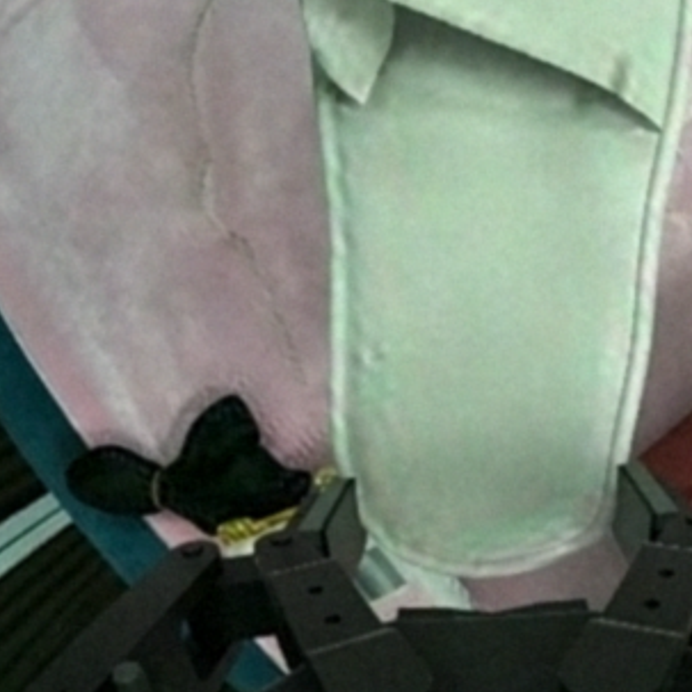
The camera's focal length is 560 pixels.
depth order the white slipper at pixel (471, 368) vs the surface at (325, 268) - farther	The surface at (325, 268)
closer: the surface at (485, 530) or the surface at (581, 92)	The surface at (581, 92)
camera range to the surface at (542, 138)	13 centimetres
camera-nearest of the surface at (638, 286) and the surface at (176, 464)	The surface at (638, 286)
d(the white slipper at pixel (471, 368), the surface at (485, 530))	4 centimetres
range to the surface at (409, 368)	14 centimetres
